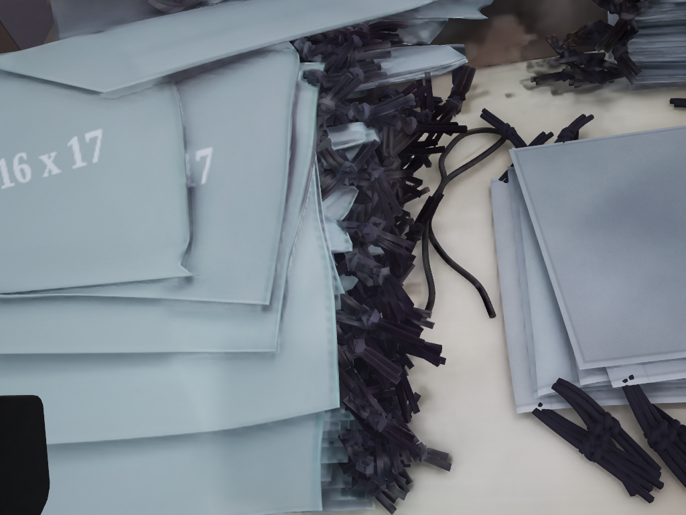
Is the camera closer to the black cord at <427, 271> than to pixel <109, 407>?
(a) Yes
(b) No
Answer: b
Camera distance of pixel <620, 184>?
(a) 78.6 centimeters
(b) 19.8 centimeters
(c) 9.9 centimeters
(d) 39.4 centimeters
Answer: d
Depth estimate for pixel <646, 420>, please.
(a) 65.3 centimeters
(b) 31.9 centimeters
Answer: b
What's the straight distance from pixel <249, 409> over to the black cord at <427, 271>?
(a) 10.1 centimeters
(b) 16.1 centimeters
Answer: b
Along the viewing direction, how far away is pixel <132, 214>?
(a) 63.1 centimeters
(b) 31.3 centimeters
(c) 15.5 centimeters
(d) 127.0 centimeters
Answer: b
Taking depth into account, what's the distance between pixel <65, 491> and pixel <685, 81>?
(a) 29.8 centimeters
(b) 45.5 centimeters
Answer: b
